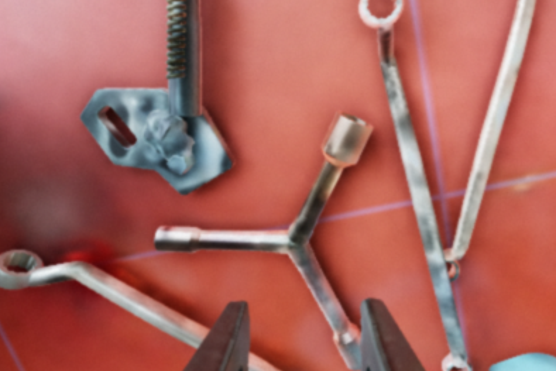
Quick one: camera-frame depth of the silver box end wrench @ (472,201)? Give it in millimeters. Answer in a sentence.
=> The distance between the lens and the silver box end wrench @ (472,201) is 195 mm.
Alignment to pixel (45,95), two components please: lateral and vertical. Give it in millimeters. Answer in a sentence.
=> In its own frame, the gripper should go toward pixel (45,95) by 146 mm to the left and 12 mm up.
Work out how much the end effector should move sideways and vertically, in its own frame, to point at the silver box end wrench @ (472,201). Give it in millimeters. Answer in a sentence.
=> To line the gripper up with the silver box end wrench @ (472,201) in its own frame, it should move 88 mm to the right and 32 mm down.
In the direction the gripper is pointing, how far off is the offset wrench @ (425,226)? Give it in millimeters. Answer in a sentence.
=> Projected onto the approach axis, the distance from the fingertips to the offset wrench @ (425,226) comes to 89 mm.
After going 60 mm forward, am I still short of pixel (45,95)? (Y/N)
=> Y
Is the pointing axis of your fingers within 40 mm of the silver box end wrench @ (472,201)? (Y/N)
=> N
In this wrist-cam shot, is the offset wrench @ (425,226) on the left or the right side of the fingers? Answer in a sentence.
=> Measured against the claw, the offset wrench @ (425,226) lies right.
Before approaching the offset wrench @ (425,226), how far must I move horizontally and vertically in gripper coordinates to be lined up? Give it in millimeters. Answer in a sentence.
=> To center the offset wrench @ (425,226) on the tool axis, the gripper moves 64 mm to the right and 47 mm down.
